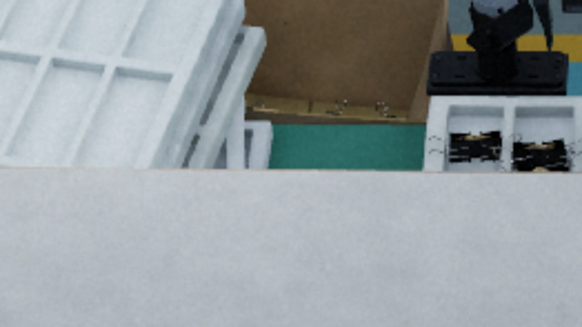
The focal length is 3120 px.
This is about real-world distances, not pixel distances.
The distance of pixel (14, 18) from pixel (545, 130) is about 0.81 m.
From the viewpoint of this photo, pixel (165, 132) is 4.45 m away.
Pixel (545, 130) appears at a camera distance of 4.61 m.
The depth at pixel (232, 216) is 4.22 m.
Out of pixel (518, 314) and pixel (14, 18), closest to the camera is pixel (518, 314).
